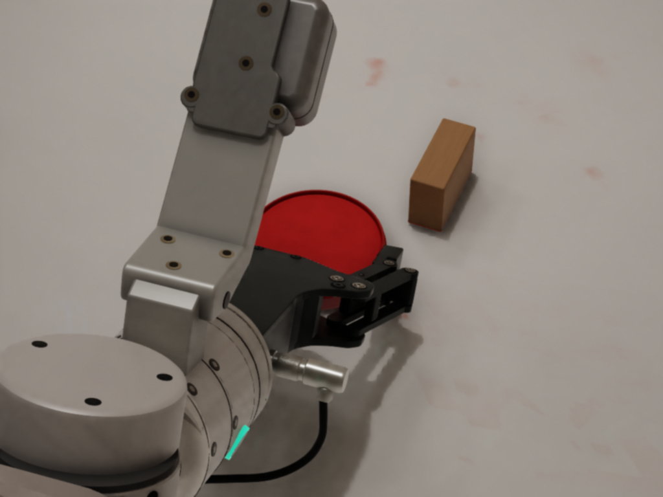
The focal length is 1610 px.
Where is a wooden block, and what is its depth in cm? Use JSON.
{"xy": [436, 169], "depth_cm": 74.4}
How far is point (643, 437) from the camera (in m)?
0.680
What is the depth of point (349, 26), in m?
0.858
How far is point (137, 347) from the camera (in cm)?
49.5
